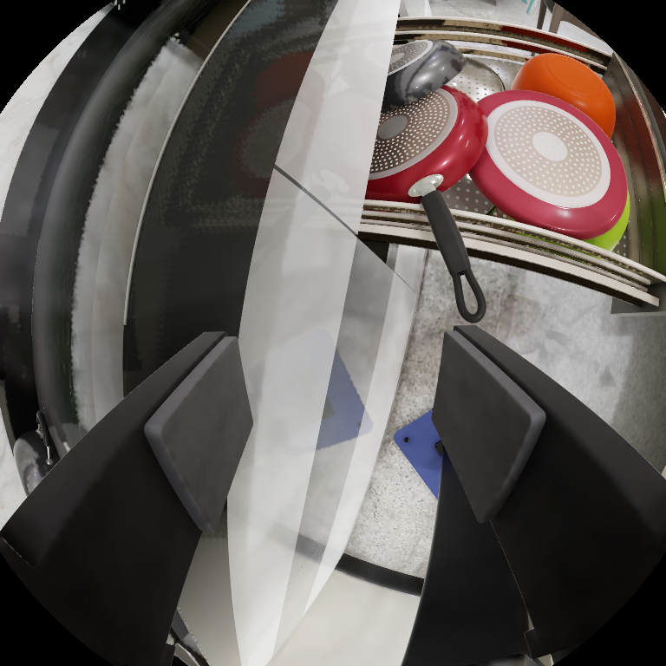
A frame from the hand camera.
Please check if the fingers are aligned to the spot at pixel 250,211 within 1 in. (Y/N) Answer: N
Calculate the end-effector-frame translation, excluding approach, that aligns the gripper with the red frying pan at pixel 409,159. Answer: 3.7 in to the right and 5.5 in up
vertical offset, wrist-cam image, gripper line to the spot at pixel 295,42 Answer: 5.5 in up
